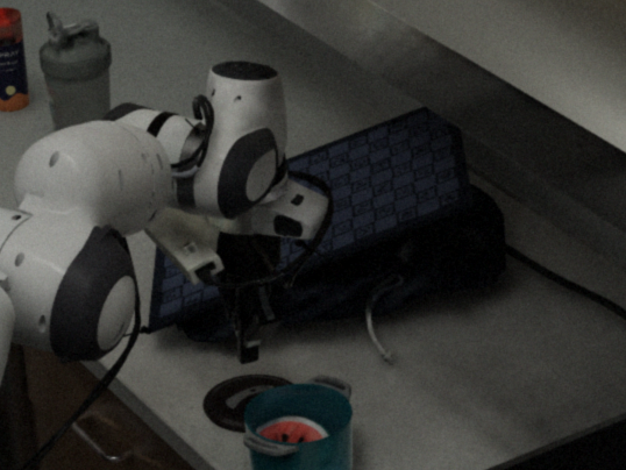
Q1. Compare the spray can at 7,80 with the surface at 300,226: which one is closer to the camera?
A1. surface at 300,226

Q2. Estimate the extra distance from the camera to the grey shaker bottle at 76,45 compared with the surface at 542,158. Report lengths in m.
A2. 1.11

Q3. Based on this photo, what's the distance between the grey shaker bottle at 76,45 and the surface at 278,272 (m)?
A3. 0.70

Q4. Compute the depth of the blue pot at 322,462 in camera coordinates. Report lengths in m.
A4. 2.60

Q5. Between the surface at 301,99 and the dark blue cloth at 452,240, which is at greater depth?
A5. surface at 301,99

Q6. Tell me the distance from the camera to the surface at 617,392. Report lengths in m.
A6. 2.79

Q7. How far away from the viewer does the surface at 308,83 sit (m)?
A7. 3.50

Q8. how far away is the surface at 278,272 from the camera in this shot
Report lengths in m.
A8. 2.56

